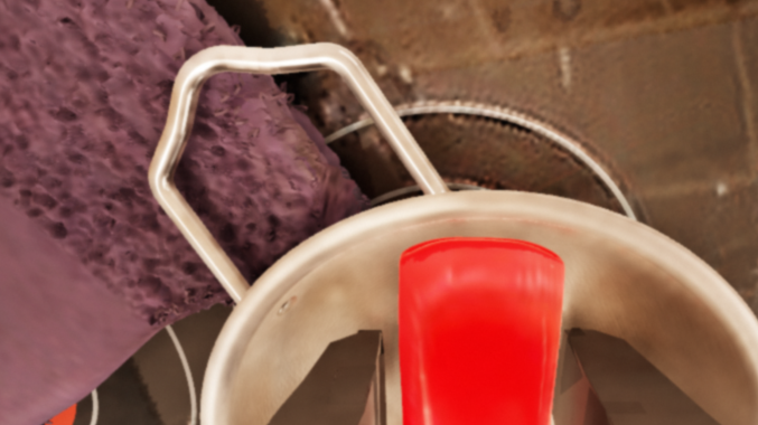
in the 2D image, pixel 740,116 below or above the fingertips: above
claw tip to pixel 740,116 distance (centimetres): 7.2
